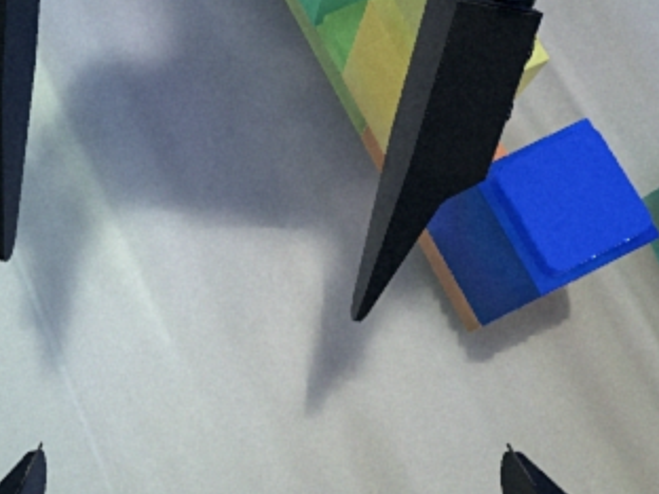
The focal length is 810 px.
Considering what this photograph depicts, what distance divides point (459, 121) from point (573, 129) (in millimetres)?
75

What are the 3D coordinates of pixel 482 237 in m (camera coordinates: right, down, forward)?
(0.035, -0.002, 0.195)

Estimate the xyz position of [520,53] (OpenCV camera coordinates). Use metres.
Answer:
(0.027, -0.028, 0.124)

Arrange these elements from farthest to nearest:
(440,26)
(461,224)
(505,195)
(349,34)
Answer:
1. (349,34)
2. (461,224)
3. (505,195)
4. (440,26)

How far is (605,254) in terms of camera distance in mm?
187

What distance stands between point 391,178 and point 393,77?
0.220ft

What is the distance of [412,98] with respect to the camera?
0.137 metres

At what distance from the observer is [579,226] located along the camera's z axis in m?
0.183

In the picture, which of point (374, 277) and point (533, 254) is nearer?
point (374, 277)

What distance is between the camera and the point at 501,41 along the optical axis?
4.86 inches

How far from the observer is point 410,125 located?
135 millimetres

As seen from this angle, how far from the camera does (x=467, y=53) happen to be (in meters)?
0.124

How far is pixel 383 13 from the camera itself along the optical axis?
0.196 metres

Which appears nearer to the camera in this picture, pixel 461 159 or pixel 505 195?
pixel 461 159

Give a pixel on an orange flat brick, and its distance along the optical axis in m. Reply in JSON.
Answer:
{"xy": [461, 311], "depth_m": 0.226}

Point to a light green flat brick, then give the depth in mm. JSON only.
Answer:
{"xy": [332, 45], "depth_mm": 235}

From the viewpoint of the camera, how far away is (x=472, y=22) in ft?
0.400

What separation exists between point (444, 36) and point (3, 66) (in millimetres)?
66

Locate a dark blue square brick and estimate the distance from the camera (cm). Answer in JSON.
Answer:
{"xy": [569, 222], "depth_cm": 18.3}
